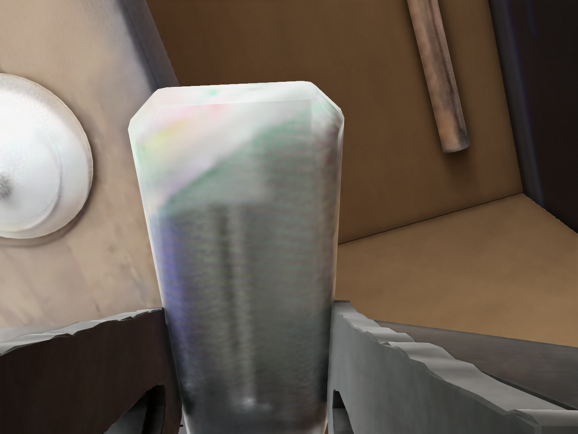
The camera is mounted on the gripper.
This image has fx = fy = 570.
How far from the camera would you say the translucent grey container near (196, 155) is? 5.5 centimeters
Find the distance between the thick wooden stick near (434, 64) and the camera. 22.2 centimeters
How far from the translucent grey container near (196, 155) is the thick wooden stick near (434, 64)? 18.8 centimeters
Point (34, 111): how much farther than point (187, 170)? 4.0 centimeters
What distance is point (478, 77) from the camera at? 23.5 centimeters
Find the depth of point (286, 214). 6.0 centimeters
Would you say point (319, 289) sits under 3 centimeters away from the camera? (Y/N) N
Please tell me the depth of point (165, 40) as seen from the camera. 23.0 centimeters
